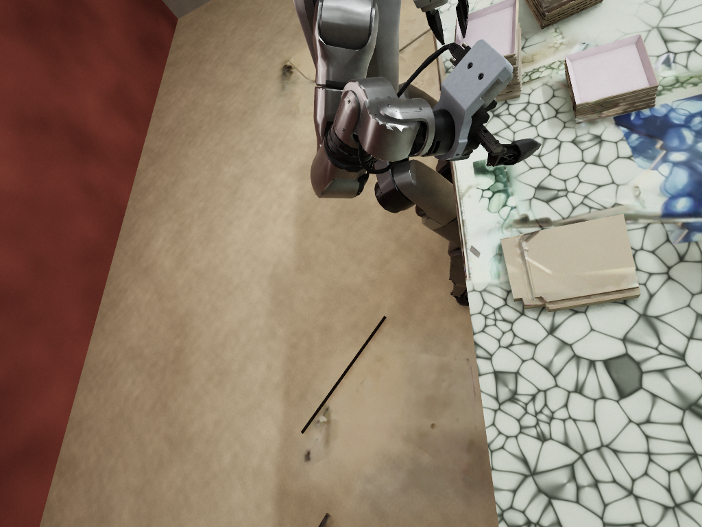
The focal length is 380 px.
Q1. which is deeper the spot at (540, 278) or the spot at (408, 155)
A1. The spot at (540, 278) sits farther back.

Q2. distance from camera to the spot at (628, 270)? [cm]
A2. Somewhere near 48.2 cm.

Q3. What's the depth of the spot at (469, 151) in this frame? [cm]
A3. About 44.5 cm from the camera.

